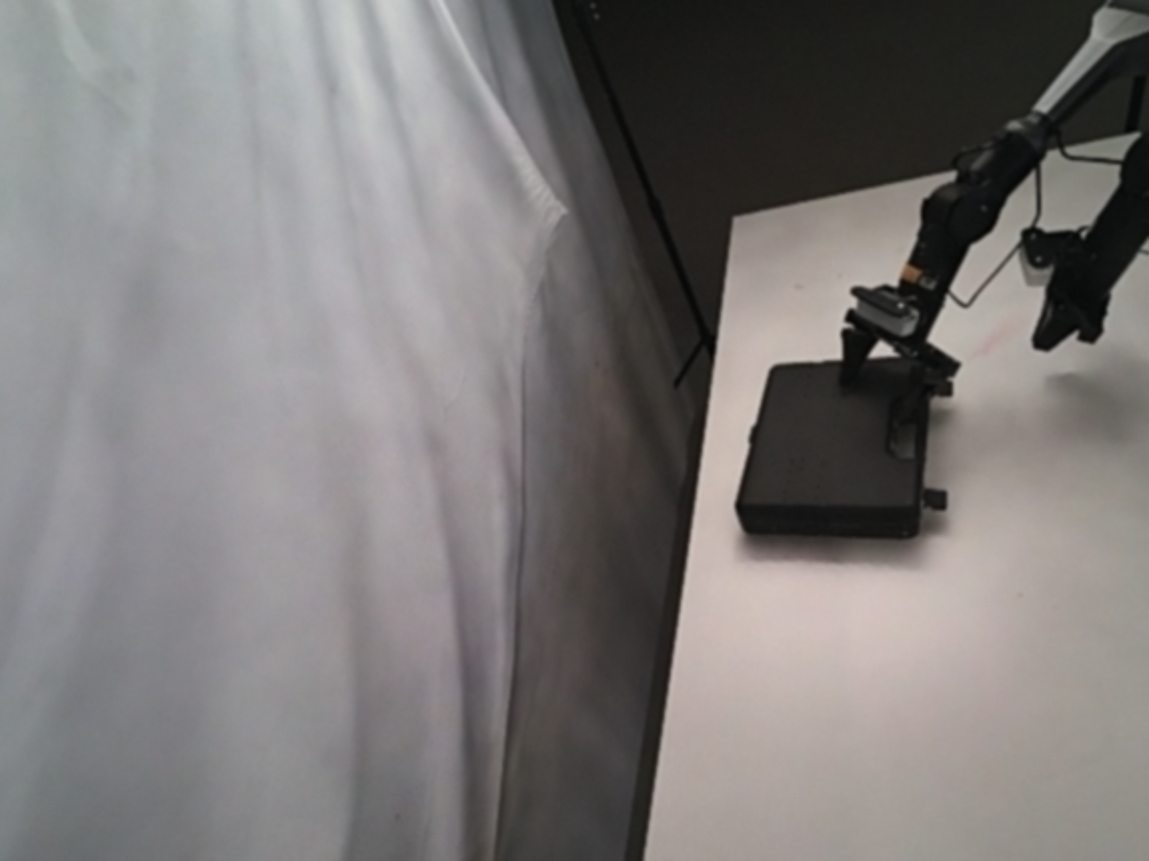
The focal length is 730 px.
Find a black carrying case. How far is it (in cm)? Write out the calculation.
Pixel: (855, 473)
Endpoints: (748, 443), (926, 449)
Apparent size = sqrt((926 - 748)^2 + (449 - 443)^2) = 178 px
Physical size ≈ 21.5 cm
Depth = focal length * physical size / apparent size = 730 * 21.5 / 178 = 88.2 cm
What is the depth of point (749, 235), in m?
1.359
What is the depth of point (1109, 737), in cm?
64.7
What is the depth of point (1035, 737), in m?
0.664
